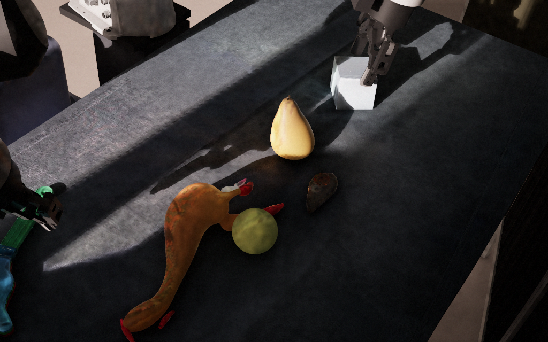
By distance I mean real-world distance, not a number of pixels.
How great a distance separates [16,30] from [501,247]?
131.0cm

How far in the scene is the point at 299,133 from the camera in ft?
3.41

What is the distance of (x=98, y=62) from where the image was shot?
4.444ft

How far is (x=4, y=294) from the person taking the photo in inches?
32.62

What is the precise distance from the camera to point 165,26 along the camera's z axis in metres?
1.27

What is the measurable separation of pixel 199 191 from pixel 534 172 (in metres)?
0.93

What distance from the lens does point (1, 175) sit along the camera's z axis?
2.238 ft

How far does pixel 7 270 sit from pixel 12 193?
0.17m

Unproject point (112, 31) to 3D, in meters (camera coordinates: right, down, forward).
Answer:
(-0.316, -0.272, 1.246)

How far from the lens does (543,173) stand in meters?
1.40

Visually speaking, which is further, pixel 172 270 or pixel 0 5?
pixel 172 270

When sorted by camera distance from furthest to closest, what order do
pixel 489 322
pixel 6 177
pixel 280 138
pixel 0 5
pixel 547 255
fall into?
pixel 489 322
pixel 547 255
pixel 280 138
pixel 6 177
pixel 0 5

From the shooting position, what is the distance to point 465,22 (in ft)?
5.77

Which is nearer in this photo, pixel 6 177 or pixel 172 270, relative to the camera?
pixel 6 177

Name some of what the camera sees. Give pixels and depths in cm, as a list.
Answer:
- yellow pear (292,140): 103.6 cm
- orange rubber chicken (187,208): 89.6 cm
- yellow green ball (257,223): 88.8 cm

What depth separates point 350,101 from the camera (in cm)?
116.2

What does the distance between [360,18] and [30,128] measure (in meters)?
0.67

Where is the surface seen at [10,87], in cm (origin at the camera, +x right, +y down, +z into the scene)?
(-47.4, -15.1, 115.0)
